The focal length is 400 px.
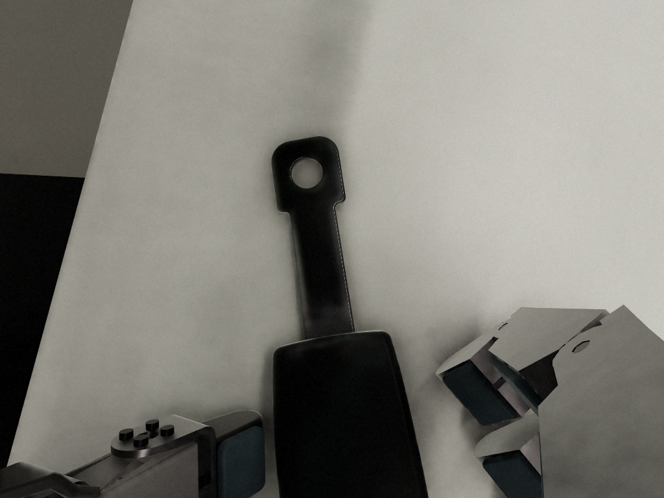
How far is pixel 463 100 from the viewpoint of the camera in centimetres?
17.6

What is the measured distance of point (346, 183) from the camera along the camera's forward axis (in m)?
0.175

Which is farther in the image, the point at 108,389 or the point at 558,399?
the point at 108,389

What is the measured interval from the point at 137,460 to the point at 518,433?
0.124m

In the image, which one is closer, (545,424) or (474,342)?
(545,424)

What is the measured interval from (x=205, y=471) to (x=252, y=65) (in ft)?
0.540

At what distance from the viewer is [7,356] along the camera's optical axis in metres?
0.407

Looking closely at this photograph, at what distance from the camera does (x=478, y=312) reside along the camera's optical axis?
166 mm

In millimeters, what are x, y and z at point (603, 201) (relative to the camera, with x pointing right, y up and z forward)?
(114, 20, 168)

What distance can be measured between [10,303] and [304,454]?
573 mm

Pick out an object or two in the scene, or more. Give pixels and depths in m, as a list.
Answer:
- black seat belt buckle (367, 450): 0.133 m

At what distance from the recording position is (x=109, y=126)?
18.4 cm

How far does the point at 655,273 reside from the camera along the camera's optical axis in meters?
0.164

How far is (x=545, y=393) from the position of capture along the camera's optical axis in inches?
3.54

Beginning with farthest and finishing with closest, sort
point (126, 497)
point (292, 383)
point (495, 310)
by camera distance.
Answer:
point (495, 310), point (292, 383), point (126, 497)

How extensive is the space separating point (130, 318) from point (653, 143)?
23.7 centimetres

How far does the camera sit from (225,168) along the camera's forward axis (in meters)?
0.179

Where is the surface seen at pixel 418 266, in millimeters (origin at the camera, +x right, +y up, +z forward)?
(37, -8, 169)
